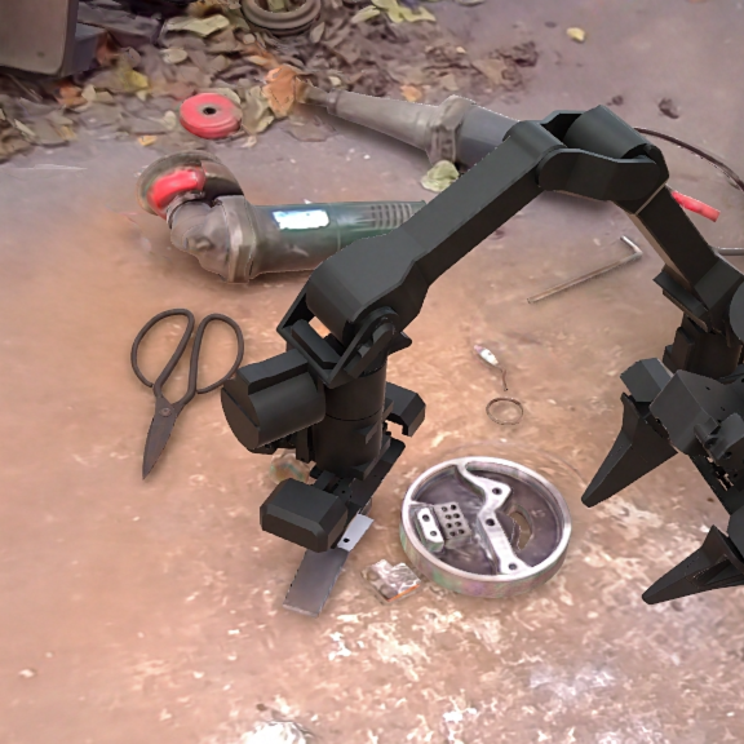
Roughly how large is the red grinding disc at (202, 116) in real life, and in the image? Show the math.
True span ≈ 6.8 cm
Opposite edges: (179, 116), (242, 116)
Apparent span = 242 - 179 = 63 px
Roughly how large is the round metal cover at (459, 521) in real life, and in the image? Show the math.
True span ≈ 14.8 cm
Opposite edges: (401, 510), (569, 543)
Apparent span = √((569 - 401)² + (543 - 510)²) = 171 px
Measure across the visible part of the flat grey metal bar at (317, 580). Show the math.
True span ≈ 3.4 cm
Opposite edges: (297, 570), (332, 587)
Apparent span = √((332 - 297)² + (587 - 570)²) = 39 px
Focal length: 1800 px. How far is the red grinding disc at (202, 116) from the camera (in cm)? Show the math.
Depth = focal length · true span / apparent span = 1800 · 6.8 / 63 = 194.3 cm
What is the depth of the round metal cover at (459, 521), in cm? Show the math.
Depth = focal length · true span / apparent span = 1800 · 14.8 / 171 = 155.8 cm
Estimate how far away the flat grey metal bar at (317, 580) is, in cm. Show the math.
Depth = focal length · true span / apparent span = 1800 · 3.4 / 39 = 156.9 cm
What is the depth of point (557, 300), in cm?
183.7
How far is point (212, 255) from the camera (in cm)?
176.8
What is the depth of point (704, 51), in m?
2.237
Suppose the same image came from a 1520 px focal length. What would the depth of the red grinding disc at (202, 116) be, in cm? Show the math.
Depth = focal length · true span / apparent span = 1520 · 6.8 / 63 = 164.1 cm
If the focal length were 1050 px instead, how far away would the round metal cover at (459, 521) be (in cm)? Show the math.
Depth = focal length · true span / apparent span = 1050 · 14.8 / 171 = 90.9 cm
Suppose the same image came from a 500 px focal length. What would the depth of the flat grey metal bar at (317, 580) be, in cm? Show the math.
Depth = focal length · true span / apparent span = 500 · 3.4 / 39 = 43.6 cm
